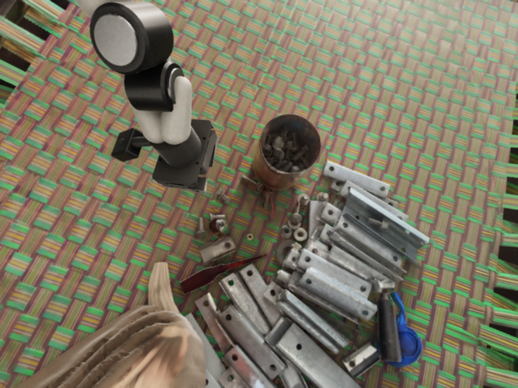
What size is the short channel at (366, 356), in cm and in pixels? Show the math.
True size: about 6.6 cm
Endpoints: (348, 369), (377, 349)
Apparent size = sqrt((377 - 348)^2 + (369 - 349)^2) = 35 px
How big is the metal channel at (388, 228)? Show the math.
True size: about 17.4 cm
Endpoints: (346, 201), (419, 248)
Apparent size = sqrt((419 - 346)^2 + (248 - 201)^2) = 87 px
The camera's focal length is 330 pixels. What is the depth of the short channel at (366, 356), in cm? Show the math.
Distance = focal length * true size / apparent size = 330 * 6.6 / 35 = 62.2 cm
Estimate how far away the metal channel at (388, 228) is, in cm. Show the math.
Distance = focal length * true size / apparent size = 330 * 17.4 / 87 = 66.0 cm
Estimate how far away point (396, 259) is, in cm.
64.8
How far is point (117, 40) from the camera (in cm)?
31.1
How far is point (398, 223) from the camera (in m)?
0.643
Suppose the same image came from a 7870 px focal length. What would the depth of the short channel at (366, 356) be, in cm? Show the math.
Distance = focal length * true size / apparent size = 7870 * 6.6 / 35 = 1484.1 cm
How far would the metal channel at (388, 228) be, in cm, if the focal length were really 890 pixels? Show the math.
Distance = focal length * true size / apparent size = 890 * 17.4 / 87 = 178.0 cm
